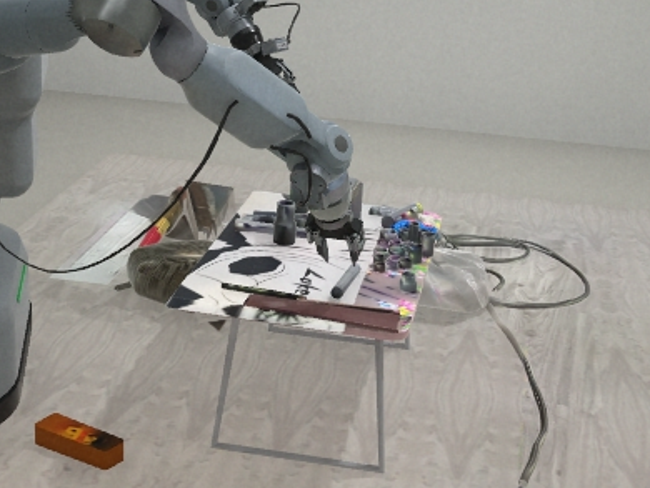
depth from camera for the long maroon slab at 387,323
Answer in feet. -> 5.9
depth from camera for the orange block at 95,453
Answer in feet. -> 6.2
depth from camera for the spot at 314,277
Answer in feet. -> 6.4
